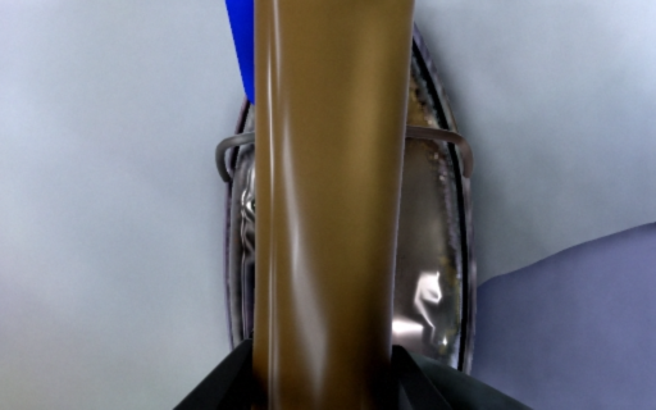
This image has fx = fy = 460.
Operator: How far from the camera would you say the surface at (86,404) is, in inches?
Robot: approx. 9.3 in
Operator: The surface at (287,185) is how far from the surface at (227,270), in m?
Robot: approx. 0.132 m
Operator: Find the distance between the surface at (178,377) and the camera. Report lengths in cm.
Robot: approx. 22.8 cm
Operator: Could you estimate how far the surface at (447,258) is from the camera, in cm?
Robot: approx. 16.6 cm
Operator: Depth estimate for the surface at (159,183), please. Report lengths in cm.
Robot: approx. 21.6 cm
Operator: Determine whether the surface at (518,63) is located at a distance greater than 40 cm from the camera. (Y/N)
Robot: N
